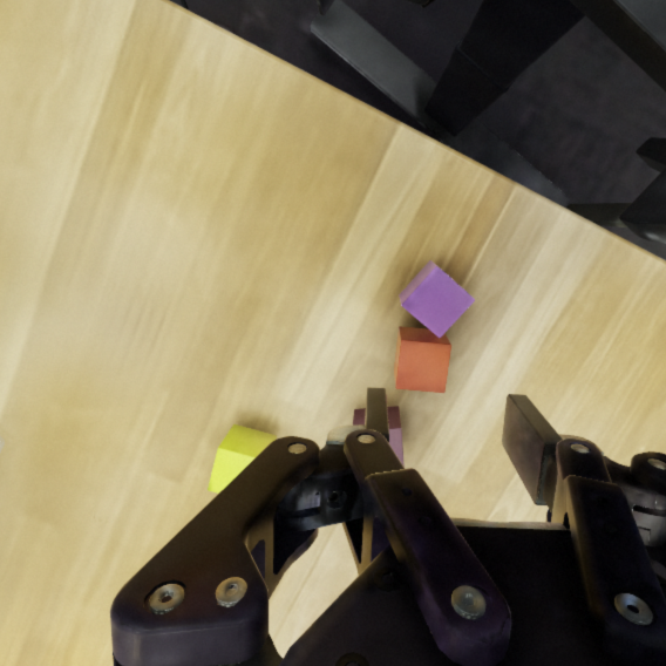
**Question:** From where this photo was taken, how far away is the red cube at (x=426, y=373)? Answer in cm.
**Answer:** 21.3

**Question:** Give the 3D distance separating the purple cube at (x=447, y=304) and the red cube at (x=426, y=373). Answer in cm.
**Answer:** 3.6

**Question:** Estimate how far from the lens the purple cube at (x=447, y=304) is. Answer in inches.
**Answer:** 8.0

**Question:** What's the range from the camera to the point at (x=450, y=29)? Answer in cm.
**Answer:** 80.8

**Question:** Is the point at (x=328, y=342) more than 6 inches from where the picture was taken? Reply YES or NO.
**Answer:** YES

